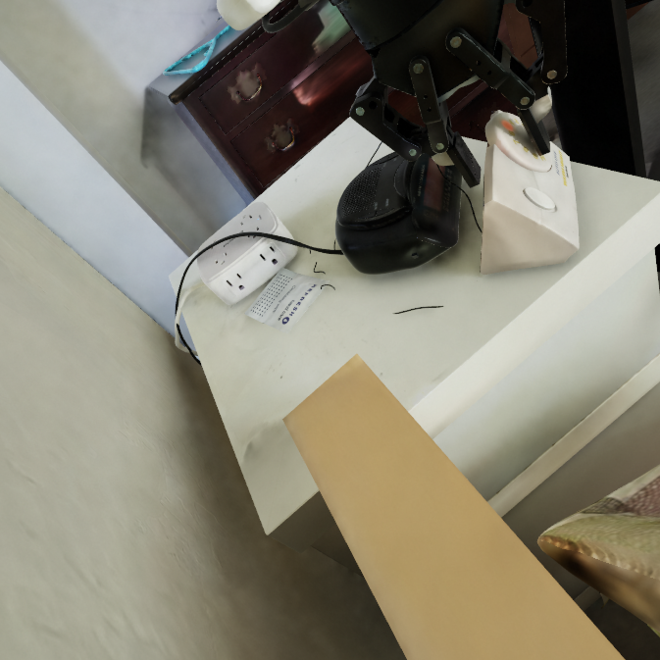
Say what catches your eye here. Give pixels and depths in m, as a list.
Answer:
- black alarm clock (386, 194): 0.395 m
- blue clothes hanger (168, 72): 1.269 m
- small white packet (269, 307): 0.477 m

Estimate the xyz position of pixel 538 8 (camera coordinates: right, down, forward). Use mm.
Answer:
(111, -172, 257)

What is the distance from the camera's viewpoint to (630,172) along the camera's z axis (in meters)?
0.808

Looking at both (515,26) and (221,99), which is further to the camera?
(515,26)

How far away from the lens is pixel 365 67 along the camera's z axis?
3.933 ft

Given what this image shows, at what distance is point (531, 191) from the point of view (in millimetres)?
309

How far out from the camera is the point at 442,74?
0.972 ft

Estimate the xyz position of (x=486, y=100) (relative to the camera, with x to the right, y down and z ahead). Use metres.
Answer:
(0.452, -0.663, 1.383)

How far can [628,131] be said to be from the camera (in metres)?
0.757

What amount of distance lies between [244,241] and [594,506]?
38.9 centimetres

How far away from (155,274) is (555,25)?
1412mm

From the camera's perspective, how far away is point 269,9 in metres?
0.226

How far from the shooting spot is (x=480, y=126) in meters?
1.412

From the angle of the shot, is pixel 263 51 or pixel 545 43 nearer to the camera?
pixel 545 43

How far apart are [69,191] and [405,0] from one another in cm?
131.3

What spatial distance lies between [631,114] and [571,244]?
60.9 centimetres

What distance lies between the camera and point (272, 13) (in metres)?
1.056
